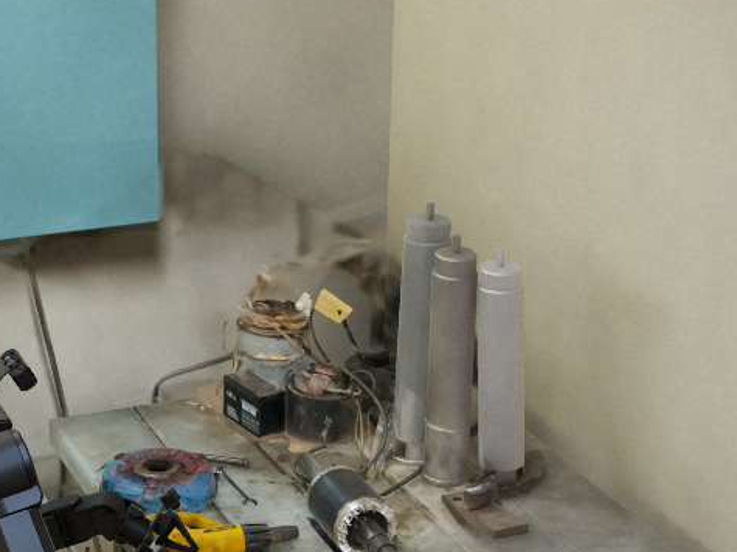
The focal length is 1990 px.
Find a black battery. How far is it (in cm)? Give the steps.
Pixel: (239, 394)
Endpoints: (254, 373), (254, 434)
Apparent span = 434 − 373 = 61 px
True span ≈ 13.8 cm
Depth = focal length × true span / apparent span = 1990 × 13.8 / 61 = 450.2 cm
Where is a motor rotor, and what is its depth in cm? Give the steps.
Pixel: (360, 532)
Endpoints: (327, 534), (375, 491)
Apparent span = √((375 − 327)² + (534 − 491)²) = 64 px
True span ≈ 12.0 cm
Depth = focal length × true span / apparent span = 1990 × 12.0 / 64 = 373.1 cm
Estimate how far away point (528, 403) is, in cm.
452.1
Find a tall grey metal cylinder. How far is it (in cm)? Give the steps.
Pixel: (444, 472)
Endpoints: (445, 486), (456, 234)
Apparent span = √((456 − 445)² + (486 − 234)²) = 252 px
True span ≈ 52.3 cm
Depth = focal length × true span / apparent span = 1990 × 52.3 / 252 = 413.0 cm
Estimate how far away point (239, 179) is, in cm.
491.7
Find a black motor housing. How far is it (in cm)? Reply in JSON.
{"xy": [325, 425], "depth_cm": 418.9}
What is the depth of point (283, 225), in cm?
500.5
